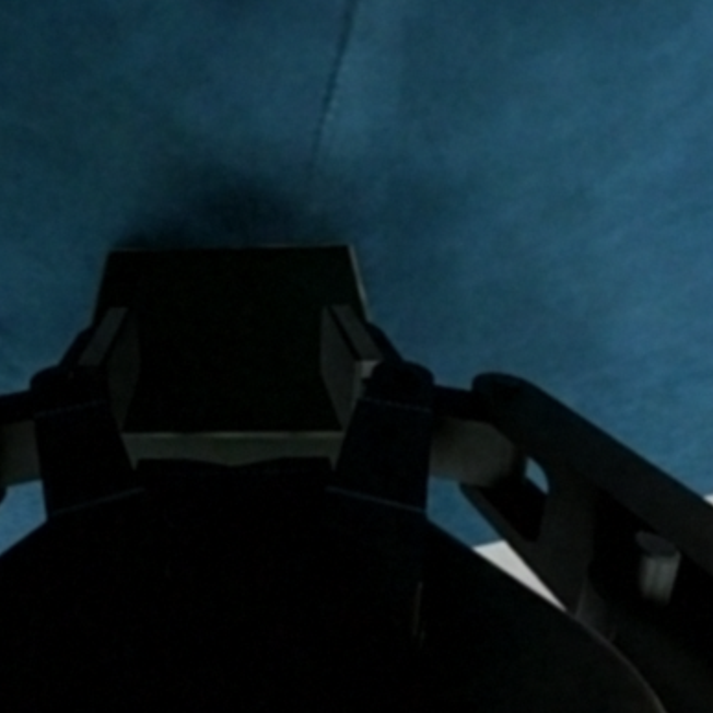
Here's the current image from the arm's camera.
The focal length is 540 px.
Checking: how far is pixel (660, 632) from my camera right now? 3.2 inches.
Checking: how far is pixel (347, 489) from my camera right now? 3.0 inches.
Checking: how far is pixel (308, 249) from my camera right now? 8.6 inches.
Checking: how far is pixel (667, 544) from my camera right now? 3.3 inches.
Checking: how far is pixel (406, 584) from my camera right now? 2.4 inches.
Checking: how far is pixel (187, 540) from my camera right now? 2.8 inches.
